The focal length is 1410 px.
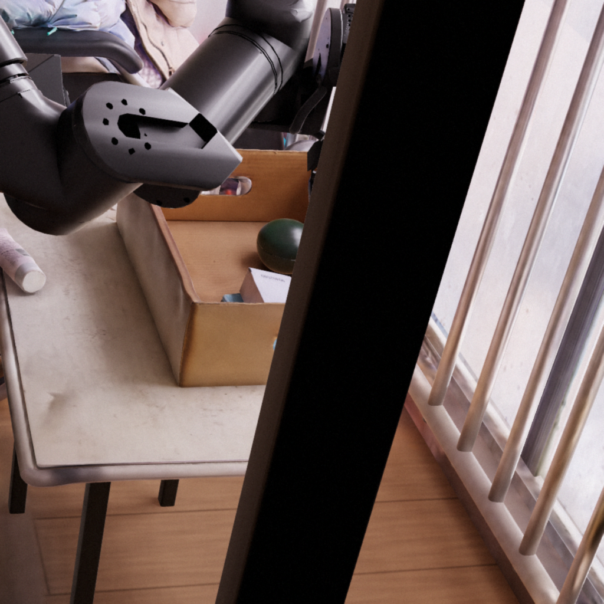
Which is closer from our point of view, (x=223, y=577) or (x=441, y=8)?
(x=441, y=8)

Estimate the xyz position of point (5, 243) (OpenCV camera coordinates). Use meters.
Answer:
(-0.346, -0.068, 1.643)

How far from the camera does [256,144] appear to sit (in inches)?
97.81

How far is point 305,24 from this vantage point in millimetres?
1187

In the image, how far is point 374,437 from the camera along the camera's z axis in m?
1.111

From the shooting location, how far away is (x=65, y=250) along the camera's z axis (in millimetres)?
1698

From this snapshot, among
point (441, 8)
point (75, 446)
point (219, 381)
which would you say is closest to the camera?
point (441, 8)

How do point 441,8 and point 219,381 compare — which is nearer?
point 441,8

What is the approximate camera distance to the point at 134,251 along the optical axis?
1.687m

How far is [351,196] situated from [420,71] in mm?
100

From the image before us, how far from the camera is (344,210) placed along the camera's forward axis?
979 millimetres

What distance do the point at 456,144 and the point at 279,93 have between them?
29.3 centimetres

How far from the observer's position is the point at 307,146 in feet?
7.431

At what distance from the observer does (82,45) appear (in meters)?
1.861

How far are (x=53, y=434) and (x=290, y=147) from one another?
95.7cm

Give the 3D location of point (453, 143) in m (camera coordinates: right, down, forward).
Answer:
(0.105, -0.110, 0.975)

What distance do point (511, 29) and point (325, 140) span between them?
150 mm
